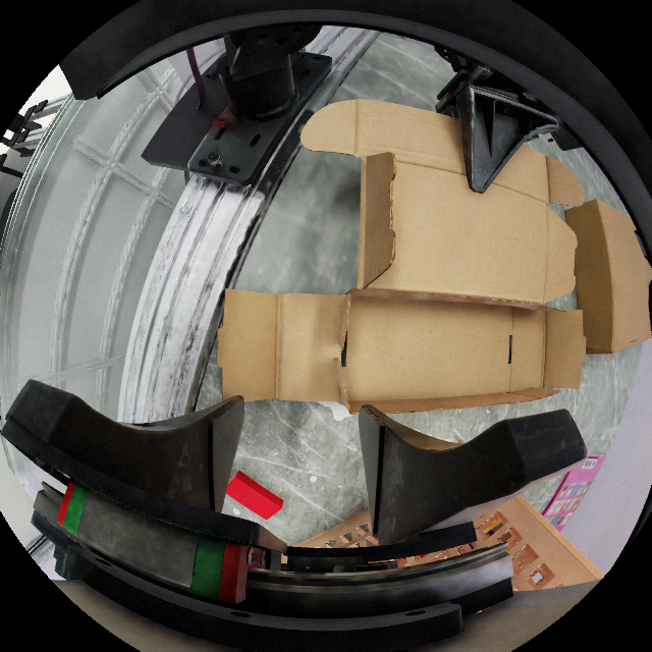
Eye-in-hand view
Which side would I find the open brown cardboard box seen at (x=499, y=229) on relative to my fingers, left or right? right
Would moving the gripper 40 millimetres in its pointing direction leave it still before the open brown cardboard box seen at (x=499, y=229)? yep
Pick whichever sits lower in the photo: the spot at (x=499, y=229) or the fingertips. the fingertips
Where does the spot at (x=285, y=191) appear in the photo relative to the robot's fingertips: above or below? above
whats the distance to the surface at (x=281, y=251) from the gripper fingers 133 millimetres
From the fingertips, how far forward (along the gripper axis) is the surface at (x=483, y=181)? 96 millimetres
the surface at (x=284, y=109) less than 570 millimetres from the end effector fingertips yep
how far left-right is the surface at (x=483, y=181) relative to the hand right 128 millimetres
